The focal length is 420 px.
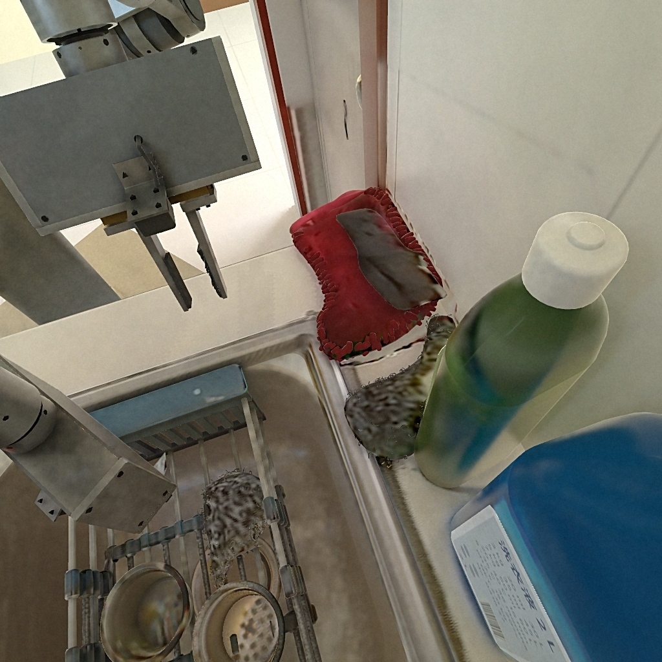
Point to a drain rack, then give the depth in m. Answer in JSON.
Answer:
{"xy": [132, 427], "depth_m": 0.416}

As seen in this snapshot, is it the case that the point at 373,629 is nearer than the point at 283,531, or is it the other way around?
the point at 283,531

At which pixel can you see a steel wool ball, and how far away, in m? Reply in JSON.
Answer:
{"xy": [223, 522], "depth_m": 0.412}

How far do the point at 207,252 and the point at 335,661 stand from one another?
448 mm

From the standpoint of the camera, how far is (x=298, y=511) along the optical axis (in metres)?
0.537

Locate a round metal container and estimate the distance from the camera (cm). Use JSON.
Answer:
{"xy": [143, 608], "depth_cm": 40.3}

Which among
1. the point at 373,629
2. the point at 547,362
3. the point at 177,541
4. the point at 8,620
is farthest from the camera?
the point at 177,541

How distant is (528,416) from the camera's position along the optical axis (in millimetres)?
234

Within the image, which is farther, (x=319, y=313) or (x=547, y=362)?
(x=319, y=313)

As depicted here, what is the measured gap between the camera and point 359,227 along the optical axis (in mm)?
456

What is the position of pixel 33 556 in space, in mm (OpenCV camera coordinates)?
(-309, 234, 436)

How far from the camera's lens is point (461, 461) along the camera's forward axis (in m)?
0.281

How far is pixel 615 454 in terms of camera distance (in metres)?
0.145

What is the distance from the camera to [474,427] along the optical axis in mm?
227

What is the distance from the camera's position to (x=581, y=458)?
5.95 inches

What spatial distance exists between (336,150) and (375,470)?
0.964 metres

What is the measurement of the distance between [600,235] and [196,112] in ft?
0.835

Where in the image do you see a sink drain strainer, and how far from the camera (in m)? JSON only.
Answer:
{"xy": [226, 612], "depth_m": 0.392}

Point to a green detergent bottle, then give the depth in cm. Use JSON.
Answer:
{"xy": [476, 431], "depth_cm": 23.2}

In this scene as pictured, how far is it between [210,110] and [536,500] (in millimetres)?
292

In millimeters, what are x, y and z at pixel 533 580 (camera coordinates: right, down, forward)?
(86, 107, 180)

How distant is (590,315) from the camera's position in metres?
0.171
